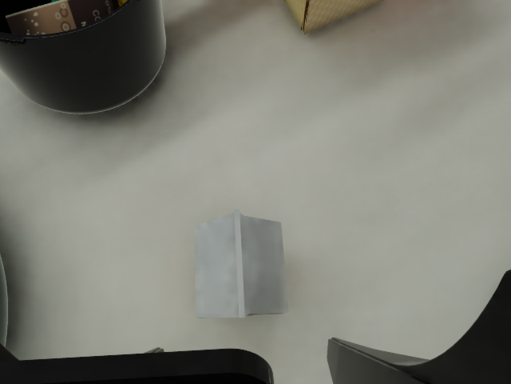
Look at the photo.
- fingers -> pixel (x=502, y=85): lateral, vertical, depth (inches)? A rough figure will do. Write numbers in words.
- Eight inches to the right, two inches up and seven inches forward
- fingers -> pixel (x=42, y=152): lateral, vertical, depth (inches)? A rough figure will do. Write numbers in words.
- Five inches to the left, one inch up and six inches forward
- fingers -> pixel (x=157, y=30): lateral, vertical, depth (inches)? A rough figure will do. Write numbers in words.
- Two inches to the left, four inches up and six inches forward
